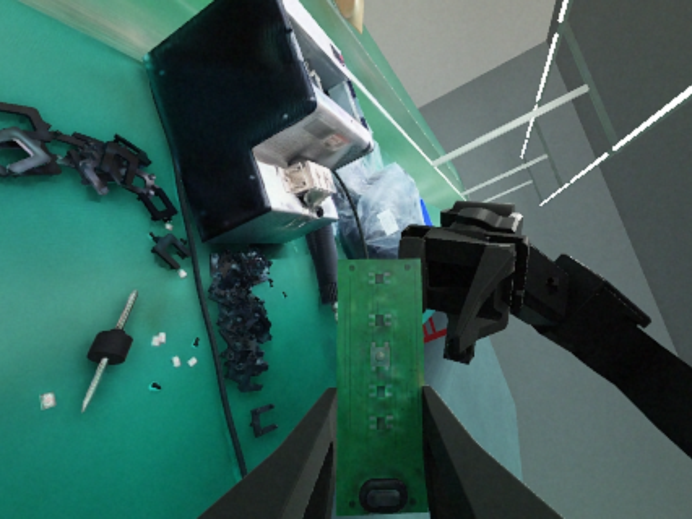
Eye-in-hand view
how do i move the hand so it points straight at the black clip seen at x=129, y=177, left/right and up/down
Shift it 6.9 inches left and 1.7 inches up.
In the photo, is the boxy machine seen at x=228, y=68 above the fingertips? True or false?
True.
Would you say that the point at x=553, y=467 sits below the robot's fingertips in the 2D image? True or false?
True.
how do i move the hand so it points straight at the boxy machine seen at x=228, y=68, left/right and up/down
Shift it 4.9 inches left and 4.8 inches up.
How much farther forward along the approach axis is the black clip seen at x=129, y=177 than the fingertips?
It's 6.5 inches.
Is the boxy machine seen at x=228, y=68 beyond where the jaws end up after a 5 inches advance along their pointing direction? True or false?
True.
